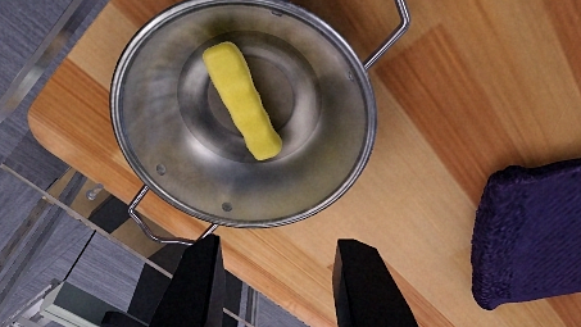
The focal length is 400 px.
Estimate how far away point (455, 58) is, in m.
0.162
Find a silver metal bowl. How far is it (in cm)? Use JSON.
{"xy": [205, 171], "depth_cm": 18.6}
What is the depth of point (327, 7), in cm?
15.1
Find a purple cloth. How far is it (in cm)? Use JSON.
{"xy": [580, 222], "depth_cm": 20.6}
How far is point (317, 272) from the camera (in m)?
0.250
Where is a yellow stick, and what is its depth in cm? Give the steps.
Pixel: (225, 76)
Endpoints: (215, 45), (271, 156)
Size in pixels = √((271 − 215)² + (156 − 45)²) = 124 px
Physical size ≈ 5.2 cm
Depth = focal length × physical size ÷ size in pixels = 400 × 5.2 ÷ 124 = 16.8 cm
